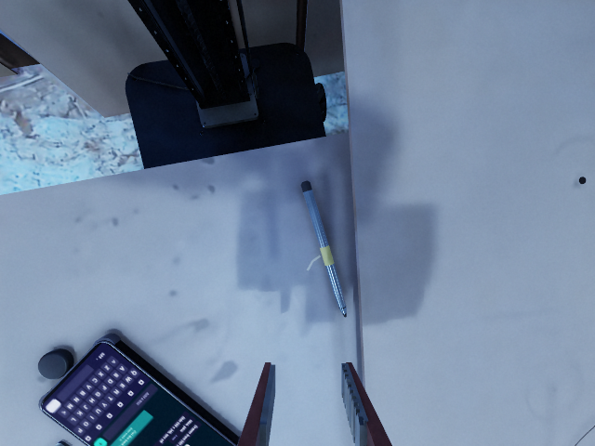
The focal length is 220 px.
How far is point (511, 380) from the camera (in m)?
0.18
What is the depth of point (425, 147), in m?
0.16
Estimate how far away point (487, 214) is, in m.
0.17
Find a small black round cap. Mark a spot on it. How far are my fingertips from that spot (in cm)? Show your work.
Where the fingertips would meet: at (308, 377), depth ≈ 13.8 cm
Small black round cap: at (50, 368), depth ≈ 17.6 cm
Forward = object depth − fingertip depth = 17.6 − 13.8 = 3.8 cm
Right of the fingertips ≈ -20.7 cm
Down from the fingertips ≈ 2.0 cm
Straight-line distance = √(forward² + right² + down²) = √(3.8² + (-20.7)² + 2.0²) = 21.1 cm
